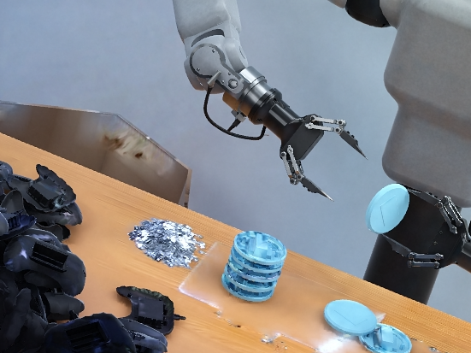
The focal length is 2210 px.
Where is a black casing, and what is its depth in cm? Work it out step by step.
Position in the image: (110, 336)
Opposite edges: (45, 352), (125, 327)
Apparent size = √((125 − 45)² + (352 − 327)²) = 84 px
Physical size ≈ 11.9 cm
Depth = focal length × physical size / apparent size = 2210 × 11.9 / 84 = 313.1 cm
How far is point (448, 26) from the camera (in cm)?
378.0
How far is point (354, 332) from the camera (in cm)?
360.8
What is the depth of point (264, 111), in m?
3.592
